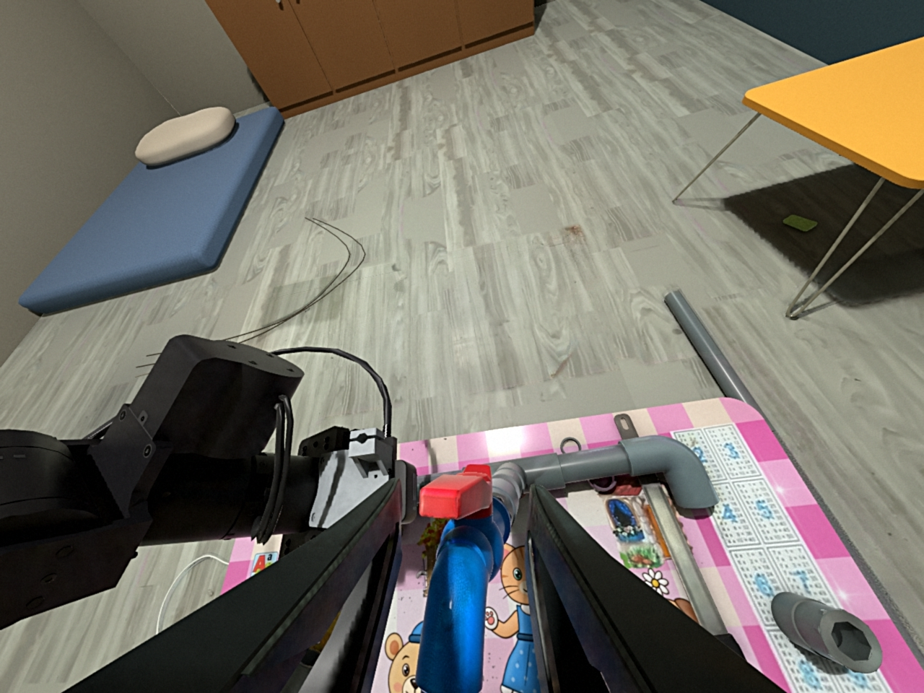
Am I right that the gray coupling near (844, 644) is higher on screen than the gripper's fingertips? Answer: No.
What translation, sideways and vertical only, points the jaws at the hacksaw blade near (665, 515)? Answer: Shift 7.1in right and 6.0in down.
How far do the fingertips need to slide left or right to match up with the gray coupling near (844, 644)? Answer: Something like 10.1in right.
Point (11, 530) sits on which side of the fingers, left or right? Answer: Point (11, 530)? left.
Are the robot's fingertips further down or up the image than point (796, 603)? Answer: In the image, the robot's fingertips appear further up.
